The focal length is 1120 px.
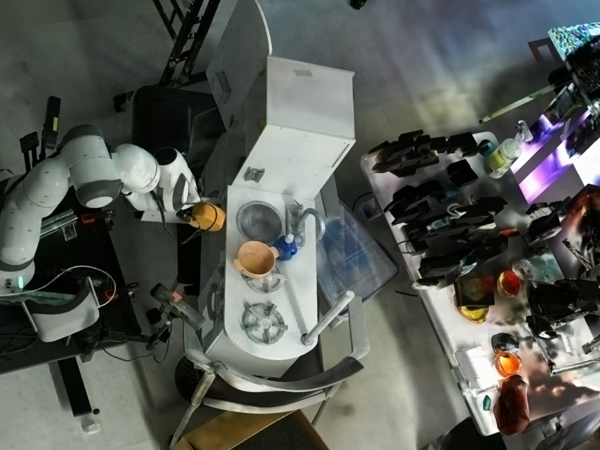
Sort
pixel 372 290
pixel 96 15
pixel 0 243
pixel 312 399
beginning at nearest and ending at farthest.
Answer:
pixel 0 243
pixel 312 399
pixel 372 290
pixel 96 15

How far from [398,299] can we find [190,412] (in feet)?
3.979

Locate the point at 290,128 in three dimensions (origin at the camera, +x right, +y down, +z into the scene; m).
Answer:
(-0.029, -0.289, 3.360)

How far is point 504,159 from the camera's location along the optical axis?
4270 mm

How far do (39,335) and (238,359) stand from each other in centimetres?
71.5

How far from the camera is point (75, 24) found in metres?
4.797

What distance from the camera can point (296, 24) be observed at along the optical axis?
5.187 metres

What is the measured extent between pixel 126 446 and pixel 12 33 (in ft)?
5.909

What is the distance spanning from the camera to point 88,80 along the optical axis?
4.693 meters

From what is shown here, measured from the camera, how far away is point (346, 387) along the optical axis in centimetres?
444.9

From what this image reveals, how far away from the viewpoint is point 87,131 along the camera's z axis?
112.16 inches

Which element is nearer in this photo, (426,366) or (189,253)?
(189,253)

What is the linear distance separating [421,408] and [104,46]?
6.627 ft

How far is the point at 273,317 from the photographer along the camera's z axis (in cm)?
348.4

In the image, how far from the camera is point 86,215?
3.544 meters

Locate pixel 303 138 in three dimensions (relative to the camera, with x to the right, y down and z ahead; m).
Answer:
(0.011, -0.263, 3.403)

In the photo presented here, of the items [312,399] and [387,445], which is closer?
[312,399]
